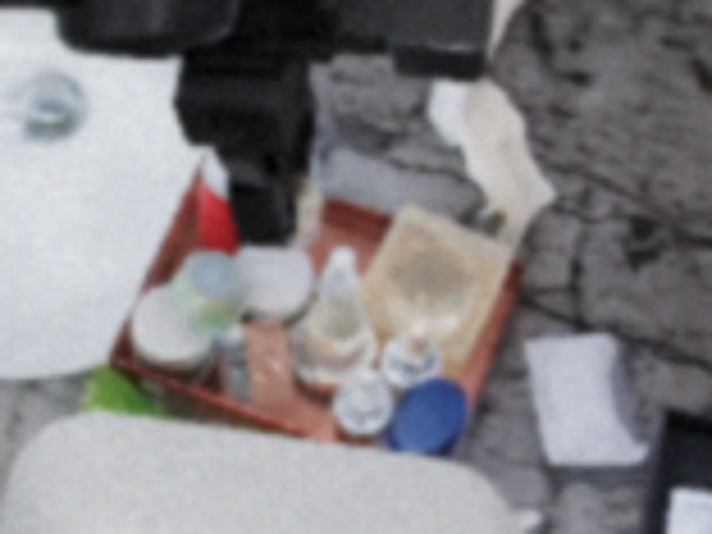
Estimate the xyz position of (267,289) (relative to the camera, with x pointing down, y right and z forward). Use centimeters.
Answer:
(1.4, -5.4, 118.6)

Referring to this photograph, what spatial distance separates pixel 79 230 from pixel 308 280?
0.289 metres

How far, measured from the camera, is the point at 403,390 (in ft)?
3.857

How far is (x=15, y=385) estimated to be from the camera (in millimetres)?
1198

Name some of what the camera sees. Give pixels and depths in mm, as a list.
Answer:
- crumpled white tissue [490, 166]: 1289 mm

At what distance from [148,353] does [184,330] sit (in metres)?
0.026

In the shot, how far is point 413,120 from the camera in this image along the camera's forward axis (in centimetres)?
131.0

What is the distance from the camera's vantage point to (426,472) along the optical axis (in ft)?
1.872

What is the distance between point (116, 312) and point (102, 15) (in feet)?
2.006

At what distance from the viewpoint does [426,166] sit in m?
1.294

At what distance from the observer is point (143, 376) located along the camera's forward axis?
1174 mm

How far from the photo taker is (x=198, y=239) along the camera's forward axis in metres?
1.250

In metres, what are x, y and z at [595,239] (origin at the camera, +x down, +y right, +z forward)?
(-0.018, 0.153, 1.280)

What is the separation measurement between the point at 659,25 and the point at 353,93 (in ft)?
0.717

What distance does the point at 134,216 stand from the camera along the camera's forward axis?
1.427m
